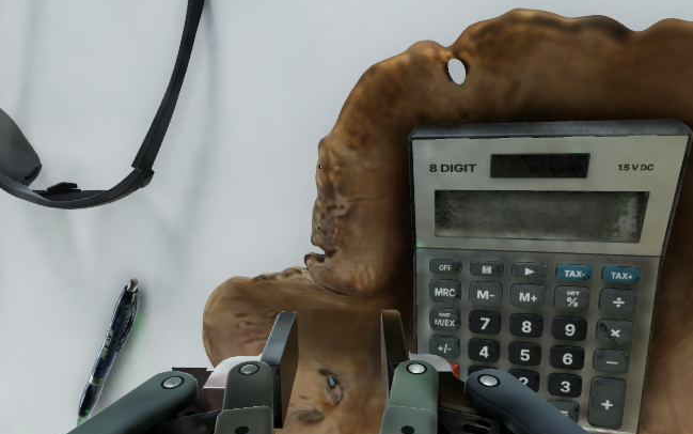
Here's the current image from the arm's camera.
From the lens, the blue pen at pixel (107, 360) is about 0.328 m away.
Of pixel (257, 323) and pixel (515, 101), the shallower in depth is pixel (515, 101).
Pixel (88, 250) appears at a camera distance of 0.322 m.
